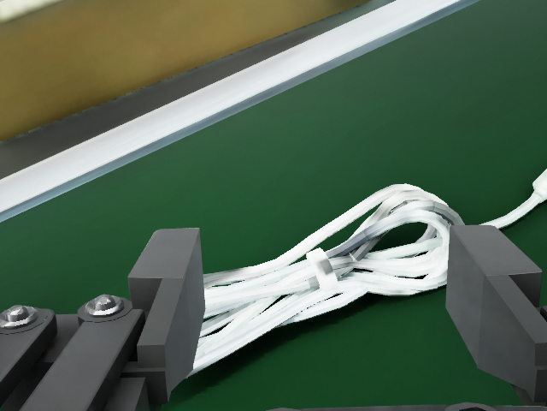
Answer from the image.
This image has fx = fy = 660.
[request] Horizontal and vertical move so the jaws point at the surface at x=279, y=51? (in millimeters)
[reply] left 5 millimeters, up 7 millimeters
[request] how far is the surface at x=279, y=51 in front of gripper along the direction its pointing
(in millimeters)
[reply] 327 millimeters
[request] In the gripper's frame, what is the left/right and up/down move toward the surface at x=182, y=9? (in millimeters)
[reply] left 66 millimeters, up 32 millimeters
[request] TCP to the surface at x=102, y=38, side/vertical/depth components? (in millimeters)
[reply] left 117 millimeters, up 15 millimeters, forward 326 millimeters
[request] From the camera, how far is the surface at x=182, y=9? (in millimeters)
[reply] 413 millimeters
